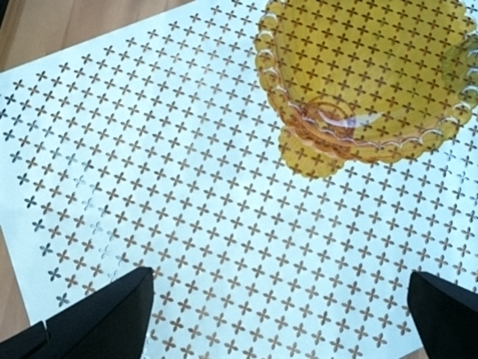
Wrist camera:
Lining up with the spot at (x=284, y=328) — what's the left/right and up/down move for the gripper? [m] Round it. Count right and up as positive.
0.01, -0.06
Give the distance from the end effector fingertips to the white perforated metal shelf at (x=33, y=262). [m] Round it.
0.14
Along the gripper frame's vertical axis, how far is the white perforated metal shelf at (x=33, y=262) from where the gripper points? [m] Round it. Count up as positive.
-0.04
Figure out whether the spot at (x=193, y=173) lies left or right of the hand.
left
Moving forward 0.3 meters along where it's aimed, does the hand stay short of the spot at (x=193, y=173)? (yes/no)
No
